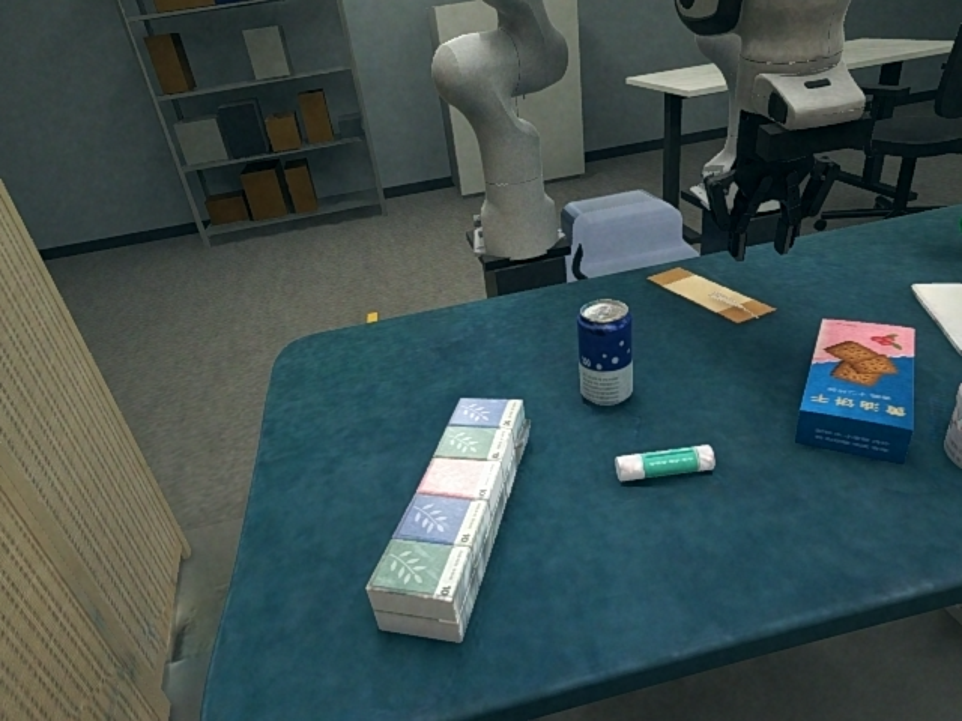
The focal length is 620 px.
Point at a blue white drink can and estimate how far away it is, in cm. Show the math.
Position in the image: (614, 368)
Endpoints: (605, 299), (605, 405)
Size in the image = 405 - 299 = 106 px
Physical size: about 12.7 cm
Depth = focal length * physical size / size in the image = 620 * 12.7 / 106 = 74.3 cm
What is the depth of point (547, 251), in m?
1.188
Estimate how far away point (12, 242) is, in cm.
118.1
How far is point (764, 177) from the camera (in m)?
0.637
